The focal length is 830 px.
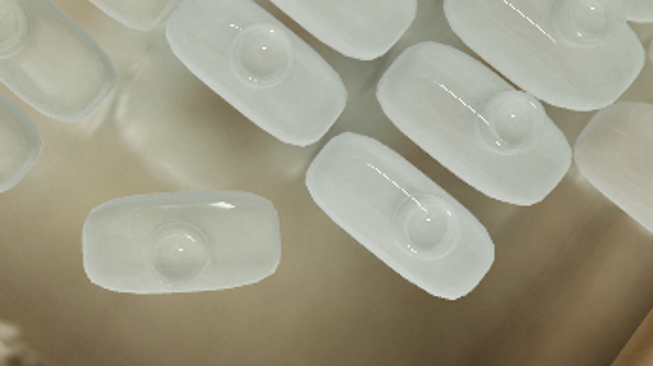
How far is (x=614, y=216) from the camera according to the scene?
20.2 centimetres

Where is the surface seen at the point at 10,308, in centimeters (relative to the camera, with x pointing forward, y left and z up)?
(18.4, 7.1, -2.8)

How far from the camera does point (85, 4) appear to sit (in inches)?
7.18

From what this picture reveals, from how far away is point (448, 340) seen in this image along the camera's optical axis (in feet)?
0.651

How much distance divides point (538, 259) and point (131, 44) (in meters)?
0.105

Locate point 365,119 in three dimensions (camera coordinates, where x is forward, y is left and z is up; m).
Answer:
(0.193, -0.009, 0.015)

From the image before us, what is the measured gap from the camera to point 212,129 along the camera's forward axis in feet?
0.617

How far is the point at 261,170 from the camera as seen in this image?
0.190 m

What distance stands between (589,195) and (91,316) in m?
0.117

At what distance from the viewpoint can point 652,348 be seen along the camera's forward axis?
7.59 inches

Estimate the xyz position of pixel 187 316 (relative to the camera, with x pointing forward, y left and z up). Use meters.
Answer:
(0.190, 0.032, -0.030)

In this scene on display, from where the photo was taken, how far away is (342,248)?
19.4cm

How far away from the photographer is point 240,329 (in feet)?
0.629

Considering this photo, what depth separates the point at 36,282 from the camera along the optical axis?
185 mm
